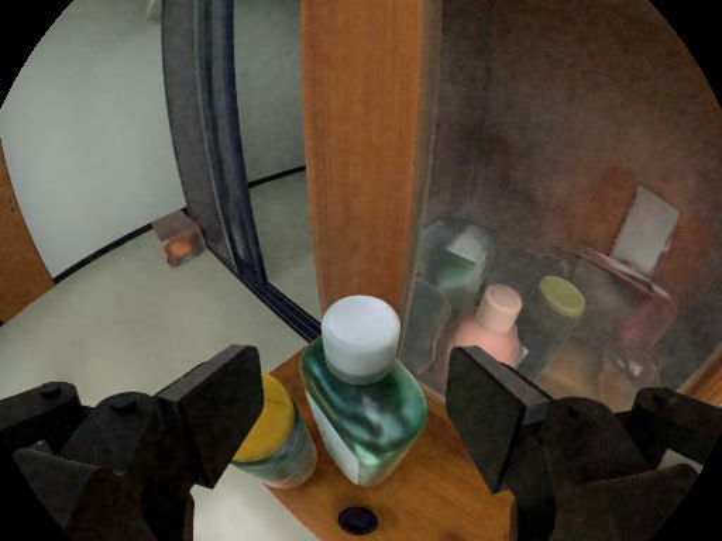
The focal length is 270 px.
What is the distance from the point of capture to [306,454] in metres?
0.172

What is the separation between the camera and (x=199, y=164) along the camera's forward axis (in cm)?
146.4

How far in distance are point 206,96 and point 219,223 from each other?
83.3 cm

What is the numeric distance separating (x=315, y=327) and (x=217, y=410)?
1416 millimetres

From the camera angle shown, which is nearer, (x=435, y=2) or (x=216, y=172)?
(x=435, y=2)

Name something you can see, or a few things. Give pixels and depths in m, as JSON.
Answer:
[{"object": "small black cap", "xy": [351, 521], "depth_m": 0.152}, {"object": "jar", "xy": [285, 475], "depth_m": 0.155}]

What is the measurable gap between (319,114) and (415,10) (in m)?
0.081

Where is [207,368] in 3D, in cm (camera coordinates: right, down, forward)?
(-3.4, 2.2, 5.1)

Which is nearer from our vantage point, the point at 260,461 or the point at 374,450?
the point at 374,450

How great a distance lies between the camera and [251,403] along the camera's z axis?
0.064 meters

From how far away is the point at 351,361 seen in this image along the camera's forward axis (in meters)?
0.095

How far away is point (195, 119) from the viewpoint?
123.9cm

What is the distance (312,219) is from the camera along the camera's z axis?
18.8cm

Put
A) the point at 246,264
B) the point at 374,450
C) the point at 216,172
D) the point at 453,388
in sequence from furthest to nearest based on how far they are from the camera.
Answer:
the point at 246,264, the point at 216,172, the point at 374,450, the point at 453,388

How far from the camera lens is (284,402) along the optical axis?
0.148 meters

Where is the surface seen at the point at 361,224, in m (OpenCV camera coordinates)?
(0.000, -0.027, 0.157)

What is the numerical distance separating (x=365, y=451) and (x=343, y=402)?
0.090 feet

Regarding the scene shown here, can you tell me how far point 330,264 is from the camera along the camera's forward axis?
0.198 meters
